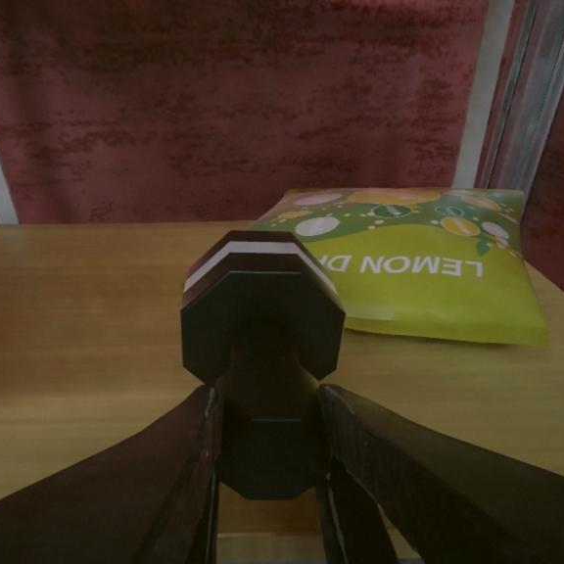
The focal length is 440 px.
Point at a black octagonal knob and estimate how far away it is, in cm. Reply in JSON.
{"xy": [293, 327], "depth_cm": 10.7}
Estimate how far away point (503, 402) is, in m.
0.14
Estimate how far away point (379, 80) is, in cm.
33.1
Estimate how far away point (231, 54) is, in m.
0.30
